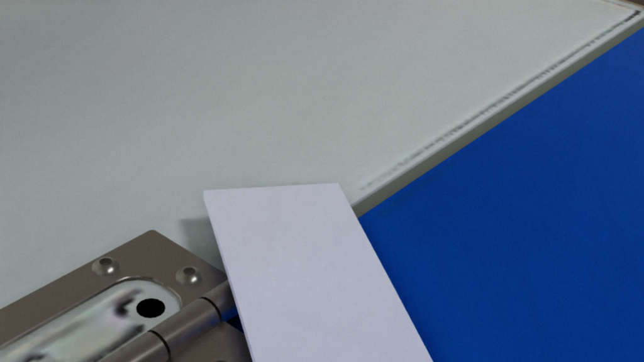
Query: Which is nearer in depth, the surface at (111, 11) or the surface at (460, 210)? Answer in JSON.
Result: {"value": "surface at (460, 210)"}
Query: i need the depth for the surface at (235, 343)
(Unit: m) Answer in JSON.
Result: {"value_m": 0.262}
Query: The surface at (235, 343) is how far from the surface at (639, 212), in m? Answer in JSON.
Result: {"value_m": 0.197}
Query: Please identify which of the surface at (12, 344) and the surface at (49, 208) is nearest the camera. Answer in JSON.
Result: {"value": "surface at (12, 344)"}
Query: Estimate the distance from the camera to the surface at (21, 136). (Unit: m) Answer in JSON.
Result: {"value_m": 0.366}
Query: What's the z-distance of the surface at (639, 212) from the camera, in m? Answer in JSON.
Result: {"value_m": 0.359}
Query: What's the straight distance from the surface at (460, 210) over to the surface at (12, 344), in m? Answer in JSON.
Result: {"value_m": 0.183}
